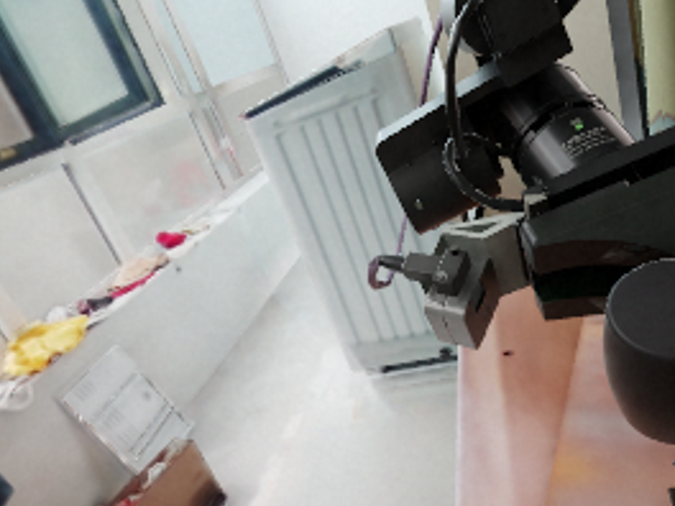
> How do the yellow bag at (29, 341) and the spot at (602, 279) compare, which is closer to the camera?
The spot at (602, 279) is closest.
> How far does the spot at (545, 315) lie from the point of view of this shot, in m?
Roughly 0.293 meters.
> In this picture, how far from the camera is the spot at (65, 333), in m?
Looks like 1.672 meters.
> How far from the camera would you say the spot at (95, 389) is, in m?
Roughly 1.633 meters.
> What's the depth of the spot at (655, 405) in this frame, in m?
Depth: 0.214 meters.
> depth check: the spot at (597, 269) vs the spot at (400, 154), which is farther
The spot at (400, 154) is deeper.
